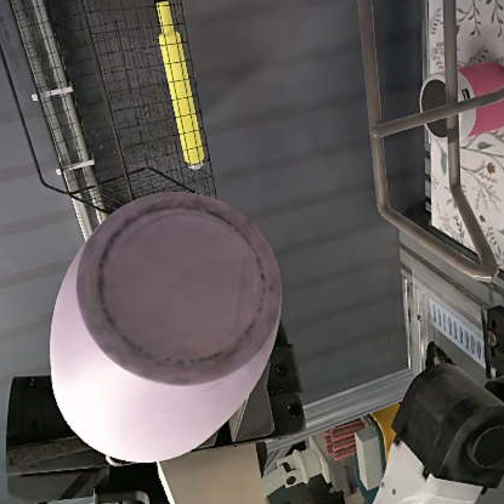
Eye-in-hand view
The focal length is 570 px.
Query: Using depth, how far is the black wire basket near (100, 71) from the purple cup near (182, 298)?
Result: 30.0 cm
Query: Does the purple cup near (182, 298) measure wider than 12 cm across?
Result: No
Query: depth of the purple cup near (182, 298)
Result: 14.6 cm
